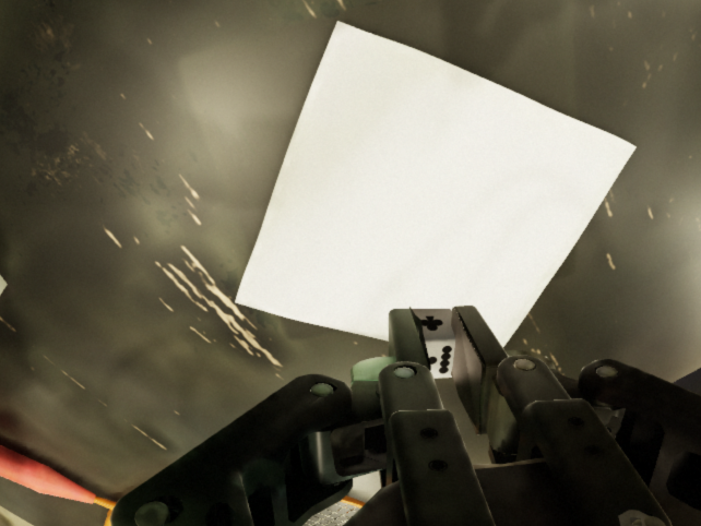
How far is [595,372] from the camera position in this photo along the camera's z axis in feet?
0.390

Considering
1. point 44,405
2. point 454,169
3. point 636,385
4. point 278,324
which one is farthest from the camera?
point 44,405

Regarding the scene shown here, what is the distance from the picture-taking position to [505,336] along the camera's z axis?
0.344m

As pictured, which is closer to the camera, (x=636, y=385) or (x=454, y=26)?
(x=636, y=385)

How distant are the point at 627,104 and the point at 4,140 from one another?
1.027ft

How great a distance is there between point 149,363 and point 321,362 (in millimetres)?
111

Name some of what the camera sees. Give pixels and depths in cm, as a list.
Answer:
- white paper napkin [479, 184]: 27.8 cm
- badminton racket [39, 481]: 40.0 cm

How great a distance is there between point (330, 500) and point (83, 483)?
0.418m

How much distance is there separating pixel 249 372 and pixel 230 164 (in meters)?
0.145

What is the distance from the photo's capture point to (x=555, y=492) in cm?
8.5

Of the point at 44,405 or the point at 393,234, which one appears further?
the point at 44,405

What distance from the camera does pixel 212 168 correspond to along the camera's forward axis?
0.269m

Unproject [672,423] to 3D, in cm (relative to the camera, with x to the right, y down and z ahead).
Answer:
(6.6, 3.4, 10.2)

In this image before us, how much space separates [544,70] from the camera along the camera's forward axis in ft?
0.801

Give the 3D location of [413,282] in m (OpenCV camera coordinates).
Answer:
(0.034, 0.011, 0.314)

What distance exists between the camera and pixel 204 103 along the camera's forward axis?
0.815 ft

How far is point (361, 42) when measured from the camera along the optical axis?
233mm

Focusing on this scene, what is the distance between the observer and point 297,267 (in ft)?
0.999
